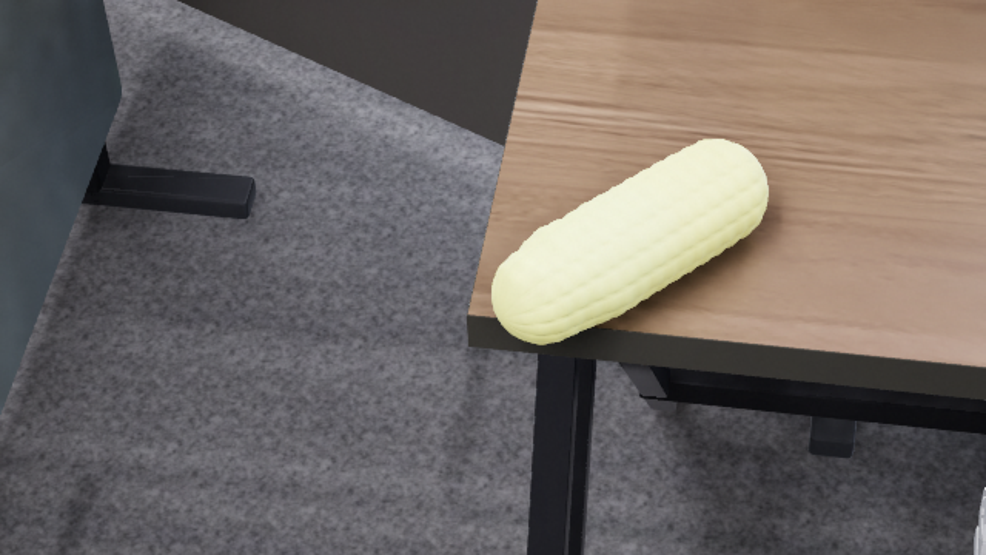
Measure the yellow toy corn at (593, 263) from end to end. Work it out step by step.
Actual size ≈ 9.4 cm
Edge pixels: (497, 317), (762, 169)
Apparent size = sqrt((762 - 497)^2 + (317 - 169)^2) = 304 px
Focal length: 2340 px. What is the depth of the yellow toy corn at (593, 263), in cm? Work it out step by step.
Distance = focal length * actual size / apparent size = 2340 * 9.4 / 304 = 72.4 cm
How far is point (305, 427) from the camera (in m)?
1.595
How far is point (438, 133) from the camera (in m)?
1.778
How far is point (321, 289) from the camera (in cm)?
167.7
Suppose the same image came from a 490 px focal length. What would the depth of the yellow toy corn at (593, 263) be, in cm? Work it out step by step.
Distance = focal length * actual size / apparent size = 490 * 9.4 / 304 = 15.2 cm
